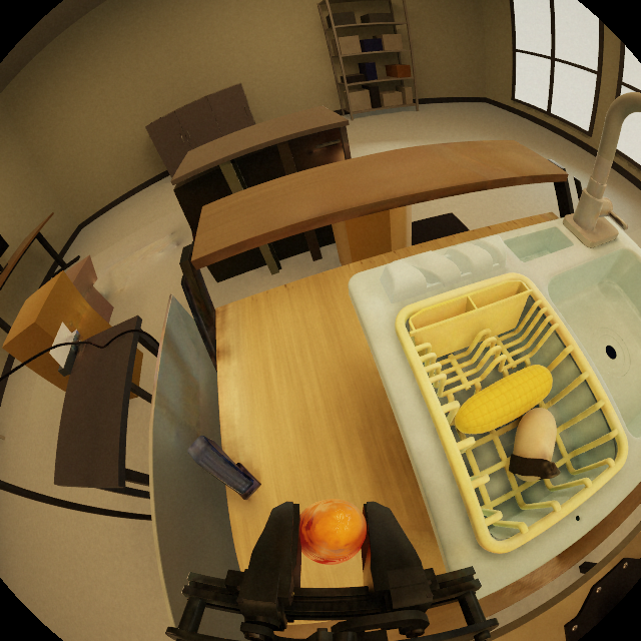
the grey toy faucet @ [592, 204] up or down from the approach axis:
up
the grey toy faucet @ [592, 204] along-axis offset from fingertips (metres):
0.12
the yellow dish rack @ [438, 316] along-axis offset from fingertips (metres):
0.12
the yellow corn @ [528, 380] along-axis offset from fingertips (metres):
0.07
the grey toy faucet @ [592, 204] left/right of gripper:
right
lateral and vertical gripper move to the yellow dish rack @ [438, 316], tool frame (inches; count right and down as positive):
(3, -3)
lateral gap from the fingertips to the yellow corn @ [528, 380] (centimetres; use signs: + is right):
15
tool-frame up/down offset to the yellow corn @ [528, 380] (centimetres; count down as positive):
-3
